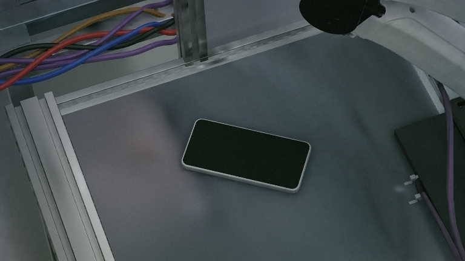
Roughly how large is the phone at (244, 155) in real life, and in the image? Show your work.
Physical size ≈ 14.0 cm
Opposite edges: (187, 142), (305, 169)
Size in pixels = sqrt((305 - 187)^2 + (169 - 142)^2) = 121 px
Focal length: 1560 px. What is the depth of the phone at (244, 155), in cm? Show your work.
Distance = focal length * physical size / size in pixels = 1560 * 14.0 / 121 = 180.5 cm
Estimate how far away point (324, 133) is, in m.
1.820
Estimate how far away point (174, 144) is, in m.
1.818
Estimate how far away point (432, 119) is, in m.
1.813
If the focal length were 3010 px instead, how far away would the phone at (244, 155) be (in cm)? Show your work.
Distance = focal length * physical size / size in pixels = 3010 * 14.0 / 121 = 348.3 cm
